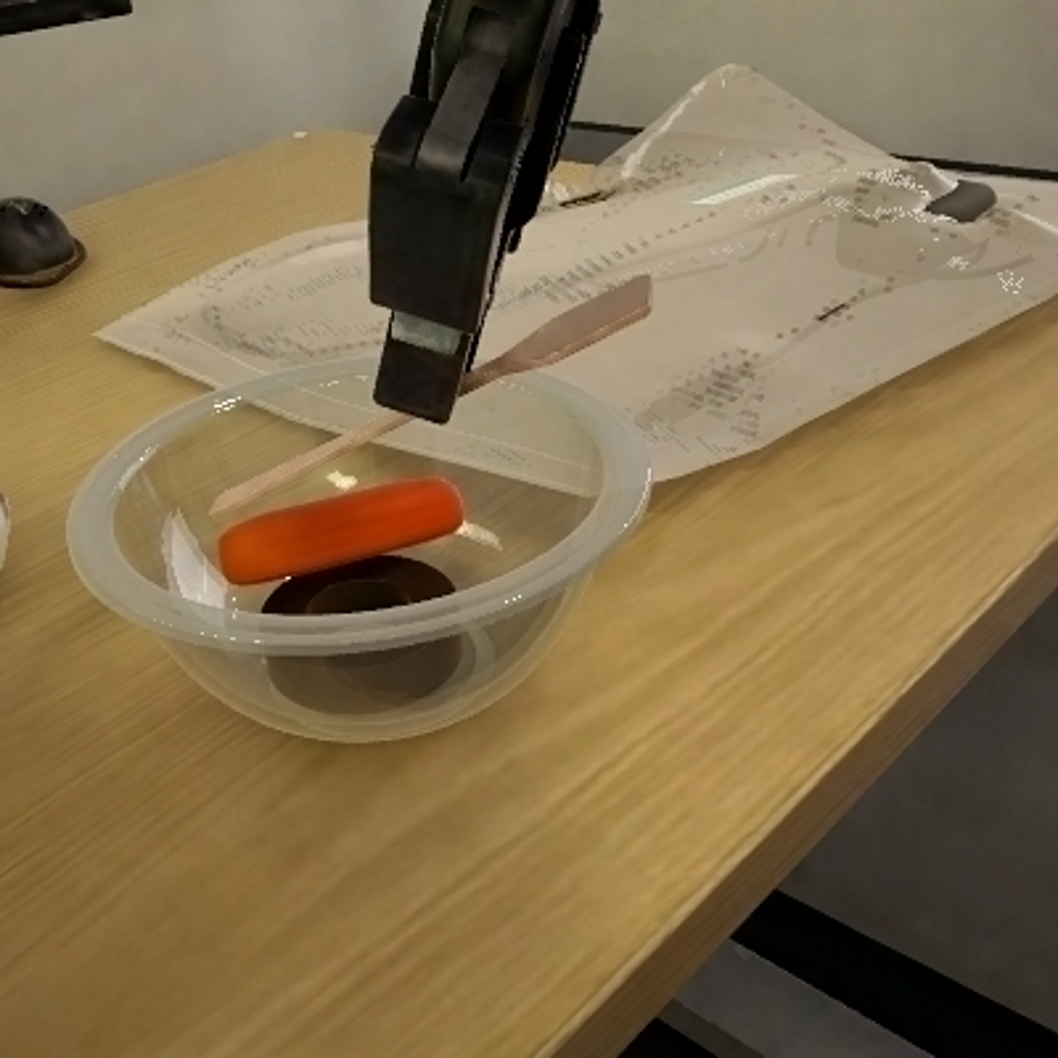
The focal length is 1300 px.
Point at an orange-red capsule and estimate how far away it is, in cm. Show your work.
Location: (398, 514)
Edge pixels: (217, 560), (460, 499)
Apparent span = sqrt((460 - 217)**2 + (560 - 499)**2) = 251 px
Physical span ~ 8.6 cm
Depth = focal length * physical span / apparent span = 1300 * 8.6 / 251 = 44.5 cm
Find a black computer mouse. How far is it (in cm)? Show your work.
Location: (17, 236)
Edge pixels: (7, 199), (7, 274)
Apparent span = 274 - 199 = 75 px
Physical span ~ 4.9 cm
Depth = focal length * physical span / apparent span = 1300 * 4.9 / 75 = 84.9 cm
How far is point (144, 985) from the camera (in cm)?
33.3
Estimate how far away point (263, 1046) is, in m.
0.313
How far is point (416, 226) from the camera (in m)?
0.266
